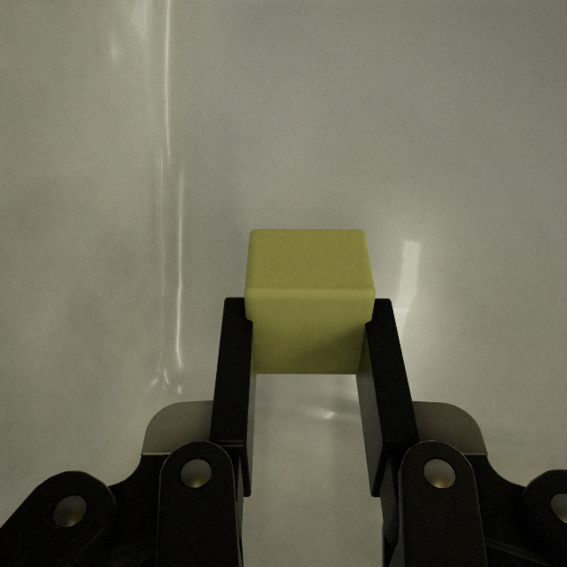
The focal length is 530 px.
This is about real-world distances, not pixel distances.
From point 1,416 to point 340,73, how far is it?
140 millimetres

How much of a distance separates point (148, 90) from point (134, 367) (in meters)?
0.102

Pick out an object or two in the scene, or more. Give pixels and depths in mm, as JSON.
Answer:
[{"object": "yellow cube", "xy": [289, 308], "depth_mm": 111}]

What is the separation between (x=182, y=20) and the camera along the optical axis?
16.5cm

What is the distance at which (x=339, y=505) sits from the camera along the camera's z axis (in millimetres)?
190

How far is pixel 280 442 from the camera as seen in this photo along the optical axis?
20.9cm

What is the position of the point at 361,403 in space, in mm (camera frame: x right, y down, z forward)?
(18, 27, 119)

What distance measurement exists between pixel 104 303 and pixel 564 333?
0.530 ft

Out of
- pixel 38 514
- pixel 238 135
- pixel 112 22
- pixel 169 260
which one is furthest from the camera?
pixel 169 260

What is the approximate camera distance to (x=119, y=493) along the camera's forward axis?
88mm

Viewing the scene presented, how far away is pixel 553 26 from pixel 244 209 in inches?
4.26

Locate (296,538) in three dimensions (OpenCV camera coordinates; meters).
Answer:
(0.004, 0.085, 0.177)

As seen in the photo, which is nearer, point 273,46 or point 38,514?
point 38,514

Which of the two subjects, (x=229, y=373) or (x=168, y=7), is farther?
(x=168, y=7)

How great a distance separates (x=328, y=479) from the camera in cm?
19.9

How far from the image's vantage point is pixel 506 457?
205 millimetres

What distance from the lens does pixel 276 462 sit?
203 millimetres

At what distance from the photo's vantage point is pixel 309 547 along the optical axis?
0.173m
